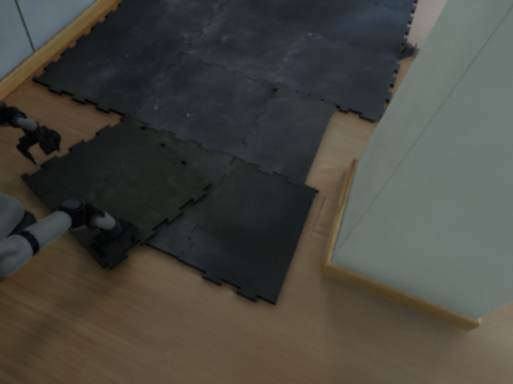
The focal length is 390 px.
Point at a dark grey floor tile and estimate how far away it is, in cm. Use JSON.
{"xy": [246, 209], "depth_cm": 139.2}
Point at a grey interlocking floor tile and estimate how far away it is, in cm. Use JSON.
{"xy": [110, 76], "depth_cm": 174.8}
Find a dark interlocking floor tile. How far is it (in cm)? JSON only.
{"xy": [129, 165], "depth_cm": 144.8}
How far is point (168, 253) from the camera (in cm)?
128.0
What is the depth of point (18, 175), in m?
1.433
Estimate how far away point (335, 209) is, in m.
1.438
